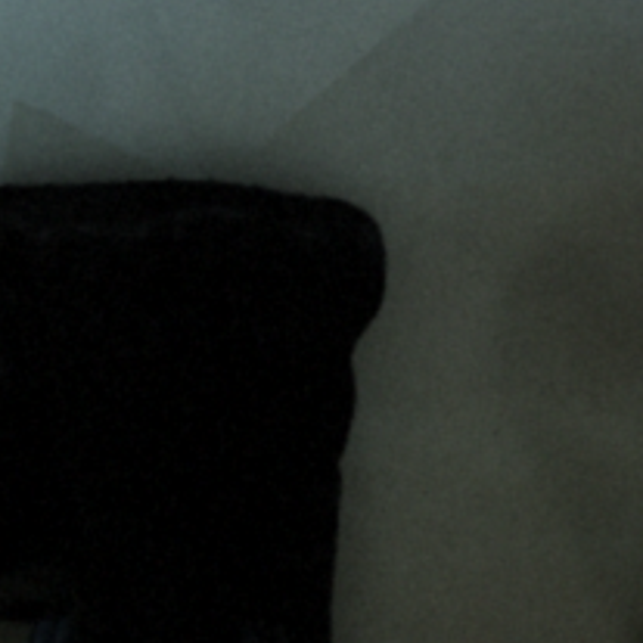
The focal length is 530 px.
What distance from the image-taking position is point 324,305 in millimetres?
122

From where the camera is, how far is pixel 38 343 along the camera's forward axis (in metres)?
0.095

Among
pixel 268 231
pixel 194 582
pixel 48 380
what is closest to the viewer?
pixel 48 380

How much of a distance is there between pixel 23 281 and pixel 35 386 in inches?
0.84

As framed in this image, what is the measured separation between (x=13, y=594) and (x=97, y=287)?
7.9 cm

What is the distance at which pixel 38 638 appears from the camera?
92mm

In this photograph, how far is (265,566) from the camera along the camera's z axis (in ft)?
0.476

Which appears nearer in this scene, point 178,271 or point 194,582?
point 178,271

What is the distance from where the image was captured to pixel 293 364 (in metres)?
0.122

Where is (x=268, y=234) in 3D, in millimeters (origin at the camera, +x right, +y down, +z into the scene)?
(-12, -18, 115)

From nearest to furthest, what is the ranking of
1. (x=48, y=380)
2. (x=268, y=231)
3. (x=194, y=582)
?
(x=48, y=380), (x=268, y=231), (x=194, y=582)

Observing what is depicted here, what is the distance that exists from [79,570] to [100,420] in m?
0.045

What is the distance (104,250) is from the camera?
10.2 cm

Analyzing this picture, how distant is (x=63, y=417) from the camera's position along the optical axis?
0.100m

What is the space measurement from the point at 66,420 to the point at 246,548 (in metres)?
0.061

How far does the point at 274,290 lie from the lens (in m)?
0.117

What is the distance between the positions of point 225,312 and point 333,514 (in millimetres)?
61

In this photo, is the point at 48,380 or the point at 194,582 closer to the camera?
the point at 48,380

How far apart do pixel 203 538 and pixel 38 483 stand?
0.040 metres

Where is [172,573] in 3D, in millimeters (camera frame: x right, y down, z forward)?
(-36, 56, 128)

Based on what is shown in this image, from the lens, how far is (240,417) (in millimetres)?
123

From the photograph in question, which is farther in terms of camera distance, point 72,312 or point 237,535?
point 237,535

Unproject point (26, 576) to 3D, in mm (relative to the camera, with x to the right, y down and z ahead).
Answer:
(-70, 61, 124)
